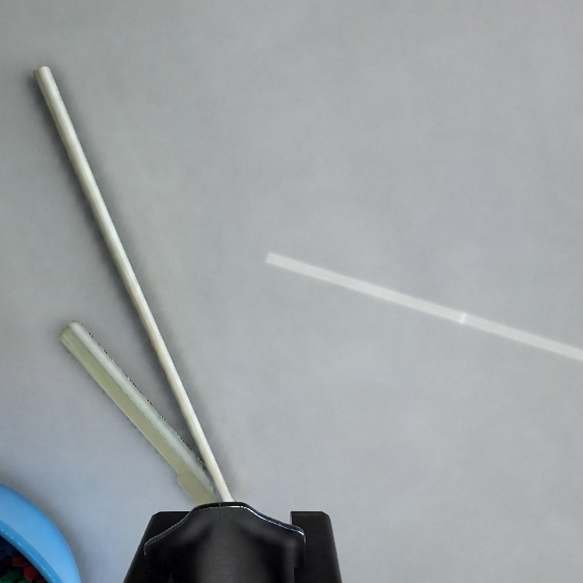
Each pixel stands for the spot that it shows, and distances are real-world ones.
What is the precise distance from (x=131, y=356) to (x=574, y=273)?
197 millimetres

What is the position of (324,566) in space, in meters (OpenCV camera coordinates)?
(0.005, 0.039, 0.090)

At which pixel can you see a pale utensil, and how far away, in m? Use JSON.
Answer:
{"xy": [81, 350], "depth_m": 0.275}

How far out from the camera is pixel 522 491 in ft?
0.952

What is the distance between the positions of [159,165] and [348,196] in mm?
82

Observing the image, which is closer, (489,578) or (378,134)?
(378,134)

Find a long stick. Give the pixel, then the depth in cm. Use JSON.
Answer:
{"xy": [160, 351], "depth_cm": 27.2}

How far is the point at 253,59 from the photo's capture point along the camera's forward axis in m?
0.265

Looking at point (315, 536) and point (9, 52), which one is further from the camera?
point (9, 52)

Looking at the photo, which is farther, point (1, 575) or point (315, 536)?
point (1, 575)

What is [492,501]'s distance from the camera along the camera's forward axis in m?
0.291

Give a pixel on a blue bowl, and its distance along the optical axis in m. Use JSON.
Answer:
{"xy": [36, 545], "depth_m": 0.234}

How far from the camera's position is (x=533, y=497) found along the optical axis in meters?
0.291

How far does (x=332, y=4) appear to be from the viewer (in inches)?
10.34

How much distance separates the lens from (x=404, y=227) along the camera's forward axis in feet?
0.900

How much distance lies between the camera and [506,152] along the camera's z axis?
0.890 feet

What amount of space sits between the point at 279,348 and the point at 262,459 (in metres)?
0.052

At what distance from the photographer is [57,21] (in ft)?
0.857

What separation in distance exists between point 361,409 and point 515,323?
3.07 inches

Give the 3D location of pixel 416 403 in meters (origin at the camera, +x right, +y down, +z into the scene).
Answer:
(0.056, 0.050, 0.284)
